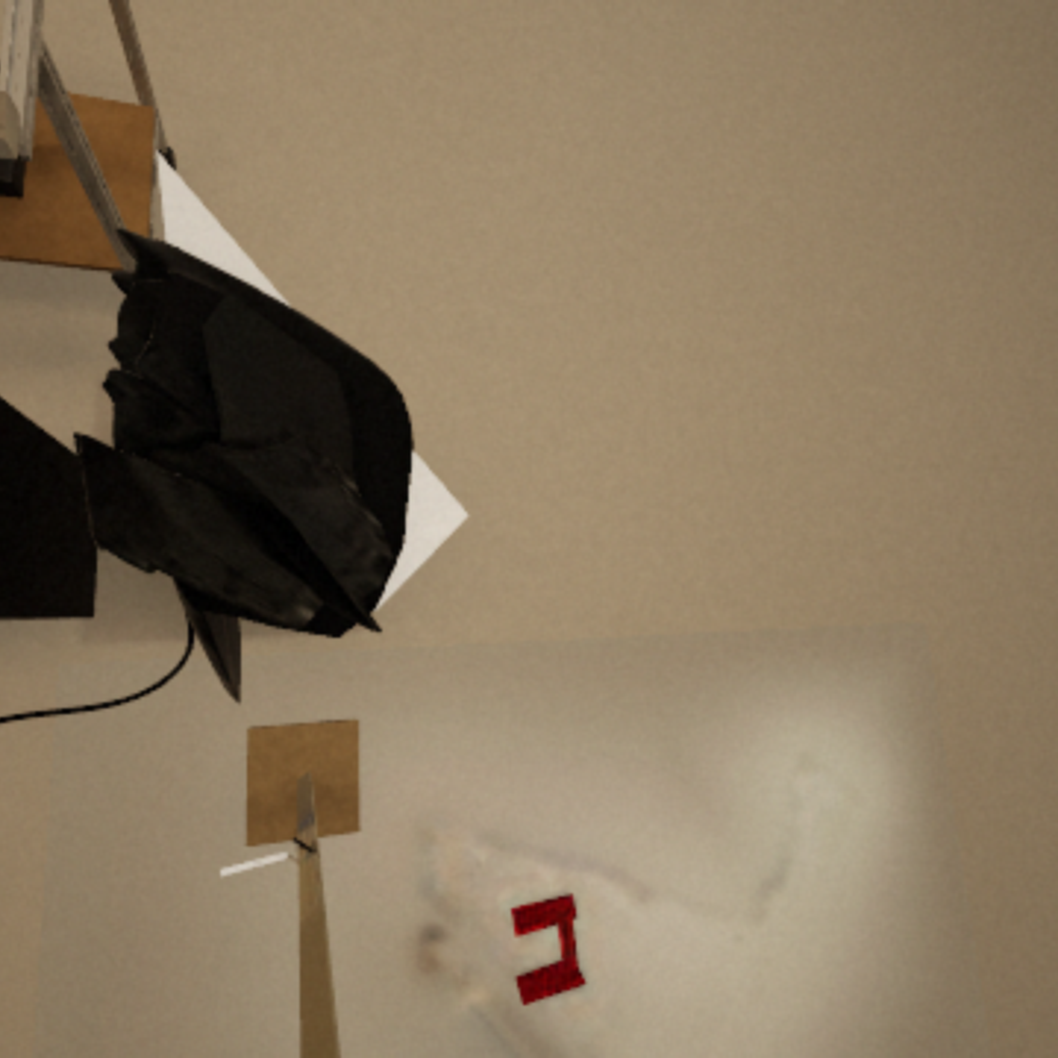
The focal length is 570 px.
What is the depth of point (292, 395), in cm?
47.9
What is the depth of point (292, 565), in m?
0.466
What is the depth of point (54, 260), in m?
0.811
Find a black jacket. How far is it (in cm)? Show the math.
Location: (295, 442)
Edges: (205, 654), (277, 299)
Span in pixels = √((277 − 205)² + (654 − 299)²) = 362 px
Physical span ≈ 33.3 cm
Distance from the camera = focal length × physical span / span in pixels = 570 × 33.3 / 362 = 52.4 cm
